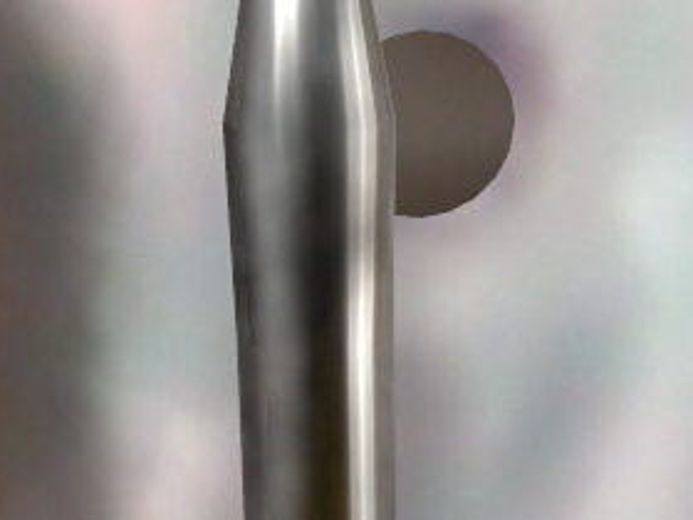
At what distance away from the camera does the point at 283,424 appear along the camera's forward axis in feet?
0.234

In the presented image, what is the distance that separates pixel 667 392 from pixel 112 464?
26mm

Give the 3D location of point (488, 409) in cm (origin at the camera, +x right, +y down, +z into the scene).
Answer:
(0.7, 0.7, 8.1)

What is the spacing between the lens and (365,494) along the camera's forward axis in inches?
2.85

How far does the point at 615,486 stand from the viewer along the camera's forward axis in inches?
3.26

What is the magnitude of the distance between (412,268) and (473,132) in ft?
0.396

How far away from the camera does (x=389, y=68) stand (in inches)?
7.90

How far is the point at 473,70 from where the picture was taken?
0.646 feet

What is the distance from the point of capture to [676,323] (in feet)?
0.266

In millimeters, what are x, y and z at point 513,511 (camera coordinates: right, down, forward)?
(8, 12, 83)

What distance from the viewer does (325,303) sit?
0.070 metres

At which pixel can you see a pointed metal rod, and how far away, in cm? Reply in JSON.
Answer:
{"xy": [298, 8], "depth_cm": 6.9}

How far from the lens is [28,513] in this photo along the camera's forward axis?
0.082 m
